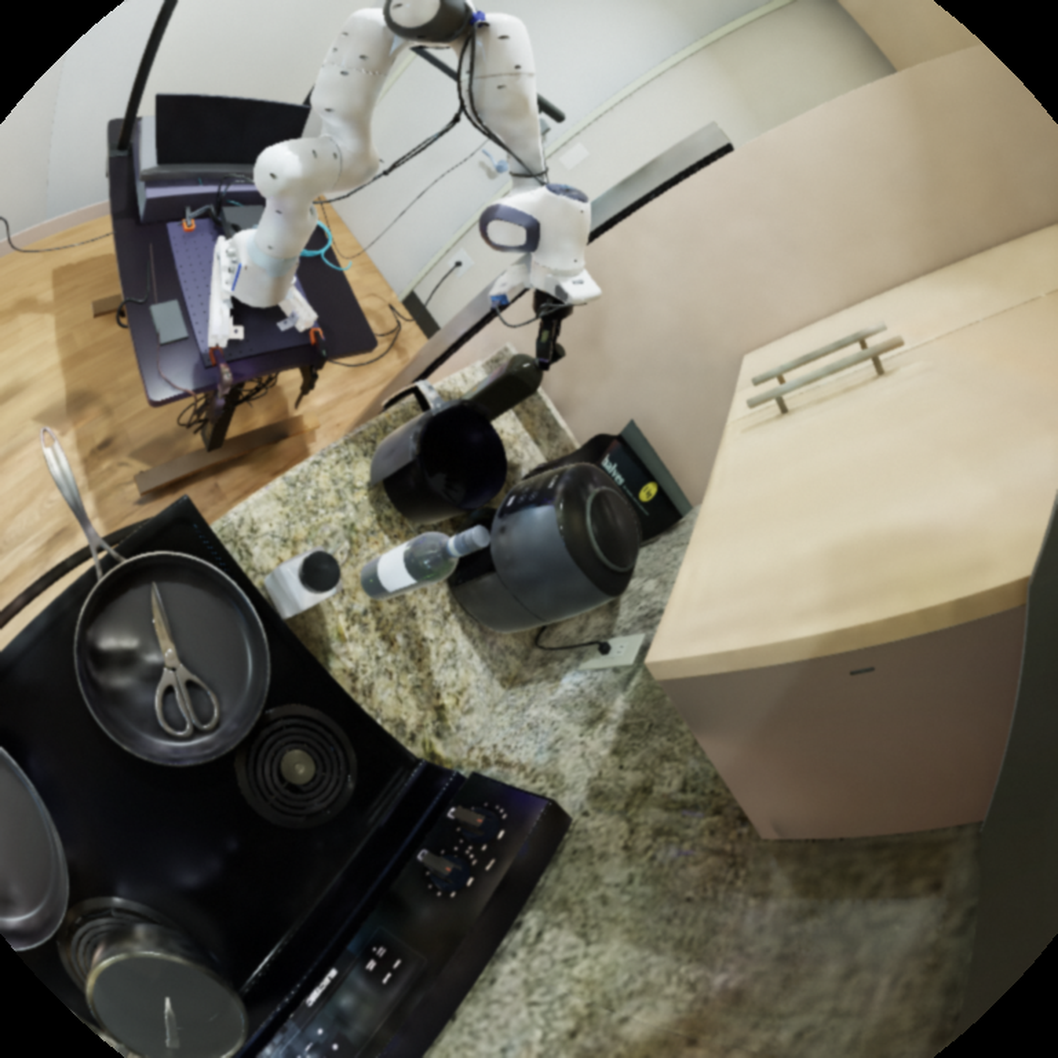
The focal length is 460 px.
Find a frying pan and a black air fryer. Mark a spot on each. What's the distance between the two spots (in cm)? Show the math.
Frying pan: pixel (226, 657), depth ~ 51.8 cm
Black air fryer: pixel (522, 577), depth ~ 74.8 cm
Gap in the image plane ~ 41.6 cm
Depth gap = 74.8 - 51.8 = 23.0 cm
Straight-line distance = sqrt(gap in the image plane**2 + depth gap**2) = sqrt(41.6**2 + 23.0**2) = 47.5 cm
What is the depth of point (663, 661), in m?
0.27
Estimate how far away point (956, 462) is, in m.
0.21
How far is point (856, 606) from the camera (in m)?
0.20
